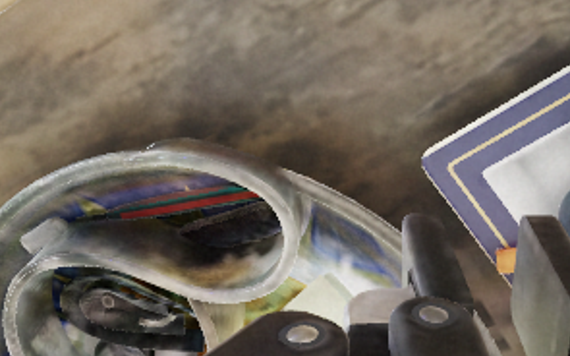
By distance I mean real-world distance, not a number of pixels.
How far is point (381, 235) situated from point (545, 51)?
94mm

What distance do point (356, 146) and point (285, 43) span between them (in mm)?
53

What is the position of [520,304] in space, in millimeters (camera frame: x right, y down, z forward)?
(44, 23, 165)

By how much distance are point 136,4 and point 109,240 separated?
0.100 meters

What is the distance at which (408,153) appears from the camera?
0.374 meters

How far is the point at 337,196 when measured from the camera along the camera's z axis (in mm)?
345

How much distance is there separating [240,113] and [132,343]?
0.422ft

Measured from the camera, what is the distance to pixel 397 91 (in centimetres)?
36.3

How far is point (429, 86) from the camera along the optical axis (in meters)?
0.358

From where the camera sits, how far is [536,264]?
6.09 inches

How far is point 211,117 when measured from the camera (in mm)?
389

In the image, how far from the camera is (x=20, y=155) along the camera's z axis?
1.388ft

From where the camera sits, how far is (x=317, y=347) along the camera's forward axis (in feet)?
0.381

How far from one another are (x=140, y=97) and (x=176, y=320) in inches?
4.21

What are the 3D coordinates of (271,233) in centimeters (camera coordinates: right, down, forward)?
(-0.6, 2.3, 38.0)

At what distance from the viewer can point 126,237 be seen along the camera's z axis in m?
0.388

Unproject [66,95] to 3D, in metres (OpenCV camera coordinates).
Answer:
(-0.097, -0.037, 0.402)
